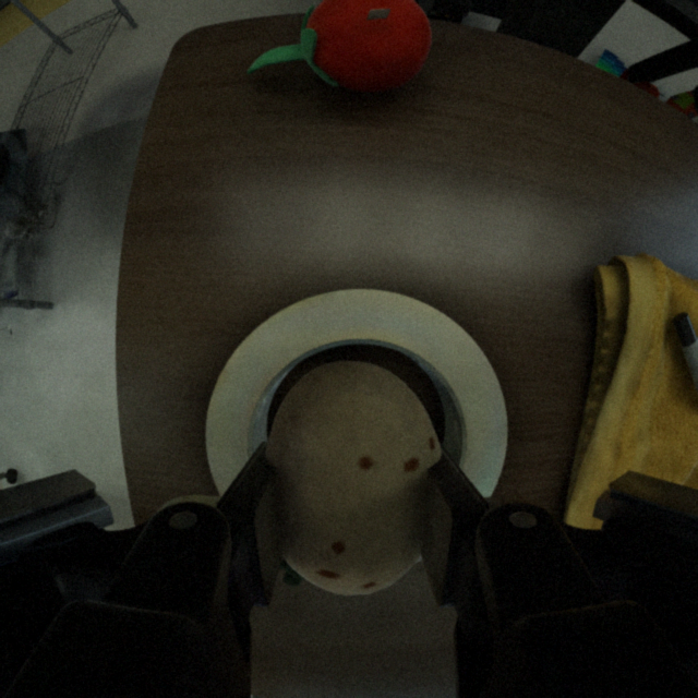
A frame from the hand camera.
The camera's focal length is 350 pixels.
Okay, the spot at pixel (278, 254) versus the plush potato at (352, 500): which one's closer to the camera?
A. the plush potato at (352, 500)
B. the spot at pixel (278, 254)

A. the plush potato at (352, 500)

What's the depth of the white masking tape roll at (481, 408) in this frame?
A. 5.5 cm
B. 11.7 cm

B. 11.7 cm

From this vantage point, how far off is the red plush toy tomato at (398, 40)?
A. 9.2 cm
B. 17.6 cm

A. 9.2 cm

